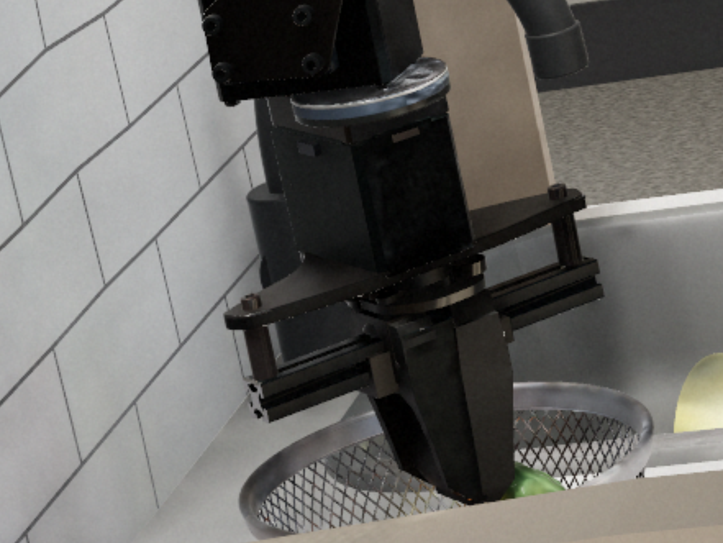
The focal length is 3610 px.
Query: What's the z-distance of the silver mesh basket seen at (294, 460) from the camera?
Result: 965 mm
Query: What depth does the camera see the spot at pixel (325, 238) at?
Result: 904 mm
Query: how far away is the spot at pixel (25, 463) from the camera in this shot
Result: 1022 mm
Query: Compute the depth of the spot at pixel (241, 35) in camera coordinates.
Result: 869 mm
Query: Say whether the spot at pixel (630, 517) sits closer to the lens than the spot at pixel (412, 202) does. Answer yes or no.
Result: yes
